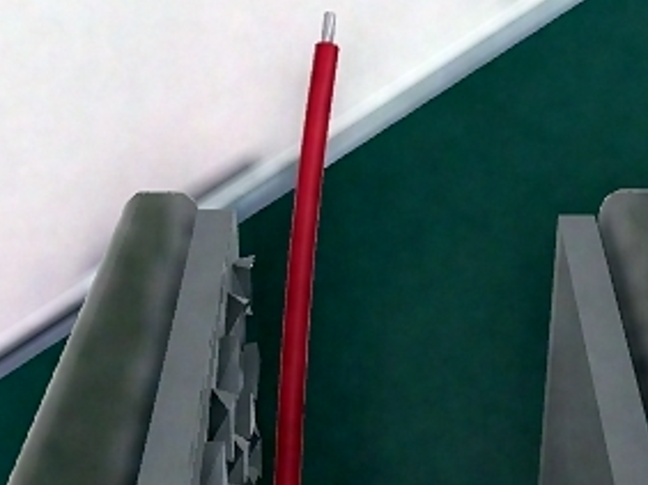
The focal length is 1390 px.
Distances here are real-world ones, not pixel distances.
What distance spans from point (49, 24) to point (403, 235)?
32 mm

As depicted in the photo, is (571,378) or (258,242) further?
(258,242)

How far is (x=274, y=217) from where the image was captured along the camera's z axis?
10.9 centimetres

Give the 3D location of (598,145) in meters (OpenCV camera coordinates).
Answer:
(0.022, -0.008, 0.110)

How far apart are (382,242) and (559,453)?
0.114ft

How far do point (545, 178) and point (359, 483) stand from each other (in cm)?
2.8

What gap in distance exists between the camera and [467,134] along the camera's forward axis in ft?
0.362

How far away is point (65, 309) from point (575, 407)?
45 millimetres

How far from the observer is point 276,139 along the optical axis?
104 millimetres

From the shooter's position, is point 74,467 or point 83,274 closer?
point 74,467

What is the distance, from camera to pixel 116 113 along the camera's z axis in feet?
0.345

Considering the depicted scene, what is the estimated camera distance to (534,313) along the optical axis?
0.106m

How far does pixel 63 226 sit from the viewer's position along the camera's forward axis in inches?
4.03

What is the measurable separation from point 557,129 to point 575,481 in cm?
4.6

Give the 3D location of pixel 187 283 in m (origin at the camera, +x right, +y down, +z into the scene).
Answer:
(-0.007, 0.002, 0.070)

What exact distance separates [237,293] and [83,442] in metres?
0.018

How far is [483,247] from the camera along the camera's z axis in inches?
4.23

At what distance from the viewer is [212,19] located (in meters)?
0.107

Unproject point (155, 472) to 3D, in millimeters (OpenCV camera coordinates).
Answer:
(-7, 10, 59)

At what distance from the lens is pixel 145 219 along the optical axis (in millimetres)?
74
